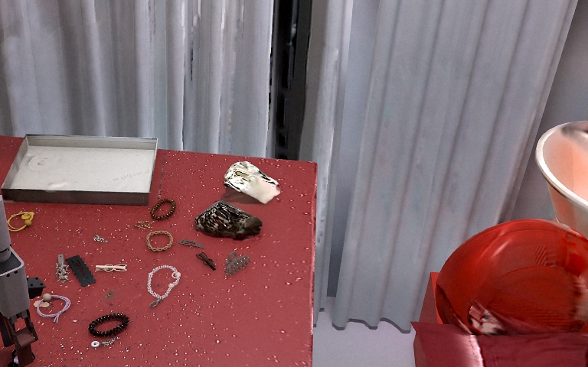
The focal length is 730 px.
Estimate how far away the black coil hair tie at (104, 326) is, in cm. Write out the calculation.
Real size ~ 6.5 cm
Edges: (90, 332), (128, 317)
Size in pixels = sqrt((128 - 90)**2 + (332 - 317)**2) = 41 px
Distance from the camera = focal length * real size / size in pixels = 730 * 6.5 / 41 = 115.7 cm
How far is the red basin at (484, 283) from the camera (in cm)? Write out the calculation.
Real size ~ 26.2 cm
Edges: (511, 221), (511, 335)
Size in pixels = 335 - 221 = 114 px
Distance from the camera = focal length * real size / size in pixels = 730 * 26.2 / 114 = 167.8 cm
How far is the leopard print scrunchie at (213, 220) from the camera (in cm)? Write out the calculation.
Real size ~ 12.0 cm
Edges: (202, 213), (260, 228)
Size in pixels = sqrt((260 - 202)**2 + (228 - 213)**2) = 60 px
Distance from the camera = focal length * real size / size in pixels = 730 * 12.0 / 60 = 146.0 cm
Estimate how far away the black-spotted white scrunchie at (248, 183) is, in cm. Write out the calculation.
Real size ~ 12.1 cm
Edges: (228, 169), (278, 194)
Size in pixels = sqrt((278 - 228)**2 + (194 - 169)**2) = 56 px
Distance from the camera = focal length * real size / size in pixels = 730 * 12.1 / 56 = 157.7 cm
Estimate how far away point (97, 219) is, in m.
1.464
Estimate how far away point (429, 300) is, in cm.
202.0
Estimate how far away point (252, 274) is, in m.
1.366
